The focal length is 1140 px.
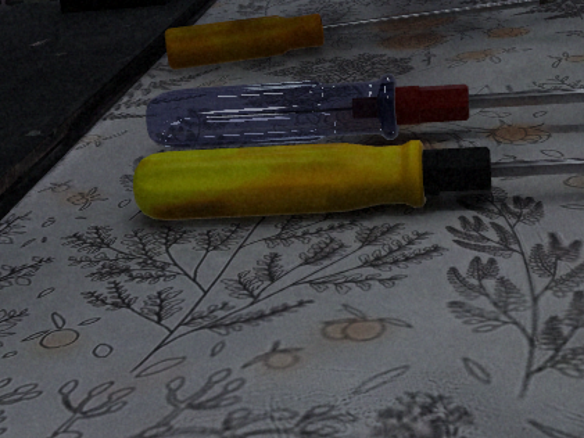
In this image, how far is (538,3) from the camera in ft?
1.642

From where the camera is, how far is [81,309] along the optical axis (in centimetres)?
27.2

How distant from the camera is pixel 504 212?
0.985 feet

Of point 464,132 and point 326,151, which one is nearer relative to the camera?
point 326,151

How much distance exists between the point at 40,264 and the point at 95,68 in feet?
0.779

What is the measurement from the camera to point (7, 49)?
58.7 cm

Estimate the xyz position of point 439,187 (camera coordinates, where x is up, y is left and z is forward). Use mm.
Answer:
(8, -39, 303)

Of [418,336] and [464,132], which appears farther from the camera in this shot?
[464,132]

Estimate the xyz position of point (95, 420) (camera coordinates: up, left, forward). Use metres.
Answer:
(-0.040, 0.039, 0.223)

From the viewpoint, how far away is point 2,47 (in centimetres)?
59.2

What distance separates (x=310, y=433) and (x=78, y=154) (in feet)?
0.676

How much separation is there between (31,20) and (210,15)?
4.93 inches

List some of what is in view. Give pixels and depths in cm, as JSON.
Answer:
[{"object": "yellow-orange screwdriver", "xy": [282, 31], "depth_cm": 48.7}]

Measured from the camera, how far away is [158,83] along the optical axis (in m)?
0.473

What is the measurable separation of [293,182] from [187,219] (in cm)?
3.5

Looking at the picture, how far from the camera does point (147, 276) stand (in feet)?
0.940

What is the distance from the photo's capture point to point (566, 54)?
1.451 ft

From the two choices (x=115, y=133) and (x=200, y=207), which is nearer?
(x=200, y=207)
